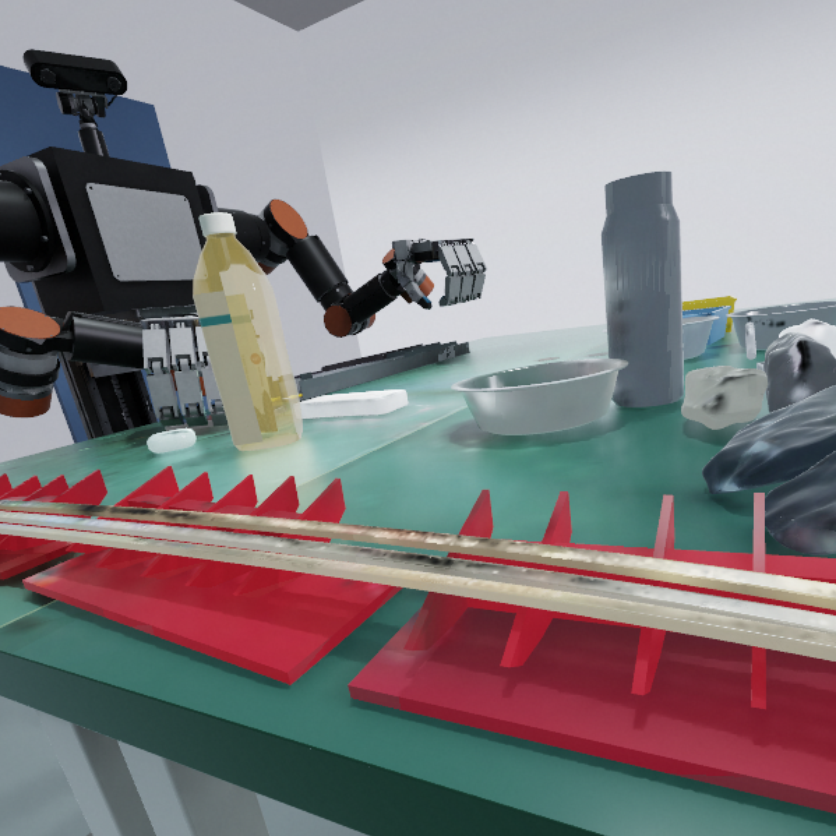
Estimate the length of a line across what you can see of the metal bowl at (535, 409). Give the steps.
True size ≈ 12.8 cm
Edge pixels: (469, 409), (613, 388)
Apparent size = sqrt((613 - 469)^2 + (409 - 388)^2) = 146 px
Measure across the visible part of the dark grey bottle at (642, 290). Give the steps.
True size ≈ 16.8 cm
Edge pixels: (640, 213), (645, 407)
Apparent size = sqrt((645 - 640)^2 + (407 - 213)^2) = 194 px
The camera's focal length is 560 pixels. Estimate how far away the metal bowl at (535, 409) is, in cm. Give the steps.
Distance from the camera = focal length * true size / apparent size = 560 * 12.8 / 146 = 49.1 cm
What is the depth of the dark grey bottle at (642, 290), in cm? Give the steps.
Distance from the camera = focal length * true size / apparent size = 560 * 16.8 / 194 = 48.5 cm
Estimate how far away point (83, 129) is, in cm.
111.8
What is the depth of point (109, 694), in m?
0.210
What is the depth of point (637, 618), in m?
0.152
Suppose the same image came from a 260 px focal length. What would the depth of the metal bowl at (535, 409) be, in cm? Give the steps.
Distance from the camera = focal length * true size / apparent size = 260 * 12.8 / 146 = 22.8 cm
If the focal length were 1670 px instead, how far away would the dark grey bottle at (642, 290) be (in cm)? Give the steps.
Distance from the camera = focal length * true size / apparent size = 1670 * 16.8 / 194 = 144.6 cm
